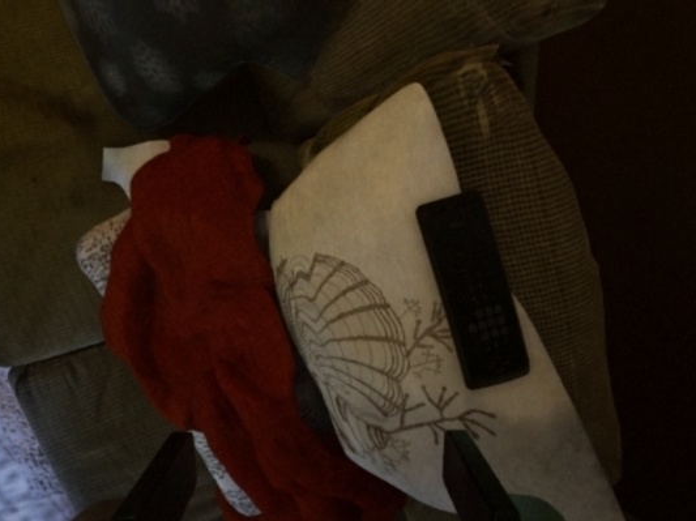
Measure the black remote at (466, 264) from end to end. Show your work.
Actual span ≈ 15.5 cm
Edge pixels: (447, 197), (501, 383)
Span in the image = √((501 - 447)² + (383 - 197)²) = 194 px
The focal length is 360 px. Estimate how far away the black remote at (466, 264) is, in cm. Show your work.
Distance from the camera = focal length · actual span / span in the image = 360 · 15.5 / 194 = 28.8 cm
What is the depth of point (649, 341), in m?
0.634
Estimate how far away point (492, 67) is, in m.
0.302
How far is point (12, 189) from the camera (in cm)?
59.4
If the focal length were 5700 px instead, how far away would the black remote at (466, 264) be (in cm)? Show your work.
Distance from the camera = focal length · actual span / span in the image = 5700 · 15.5 / 194 = 455.4 cm
